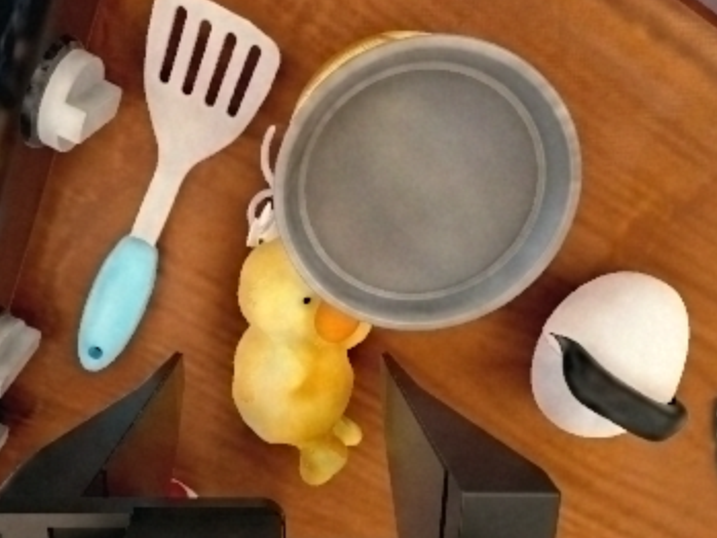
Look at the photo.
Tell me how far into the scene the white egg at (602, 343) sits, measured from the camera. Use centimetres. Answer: 17.1 centimetres
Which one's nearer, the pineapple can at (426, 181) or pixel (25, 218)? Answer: The pineapple can at (426, 181)
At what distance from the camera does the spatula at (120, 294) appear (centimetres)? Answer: 17.8 centimetres
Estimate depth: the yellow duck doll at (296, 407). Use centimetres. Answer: 16.5 centimetres
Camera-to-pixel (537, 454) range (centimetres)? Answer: 22.8 centimetres
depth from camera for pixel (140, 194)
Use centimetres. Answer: 17.4 centimetres
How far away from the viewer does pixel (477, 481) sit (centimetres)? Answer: 11.9 centimetres
